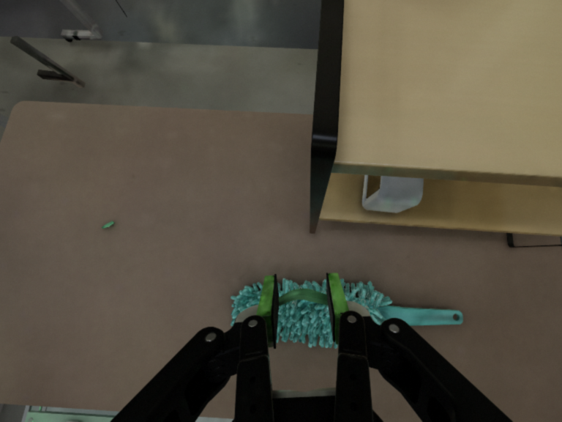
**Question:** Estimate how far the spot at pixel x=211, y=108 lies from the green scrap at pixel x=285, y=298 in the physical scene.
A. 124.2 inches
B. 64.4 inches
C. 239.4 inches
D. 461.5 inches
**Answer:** B

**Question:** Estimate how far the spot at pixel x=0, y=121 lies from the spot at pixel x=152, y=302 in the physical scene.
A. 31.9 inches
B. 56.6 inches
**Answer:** B

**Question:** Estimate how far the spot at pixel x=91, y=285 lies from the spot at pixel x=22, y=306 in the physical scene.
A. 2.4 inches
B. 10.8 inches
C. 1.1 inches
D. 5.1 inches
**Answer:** D

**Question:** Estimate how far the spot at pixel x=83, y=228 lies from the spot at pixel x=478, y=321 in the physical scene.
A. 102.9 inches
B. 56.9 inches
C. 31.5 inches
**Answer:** C

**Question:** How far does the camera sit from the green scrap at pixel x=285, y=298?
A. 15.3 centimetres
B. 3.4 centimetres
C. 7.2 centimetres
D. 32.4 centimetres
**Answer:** A

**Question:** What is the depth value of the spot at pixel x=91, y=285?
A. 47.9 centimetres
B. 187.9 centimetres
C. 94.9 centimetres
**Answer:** A

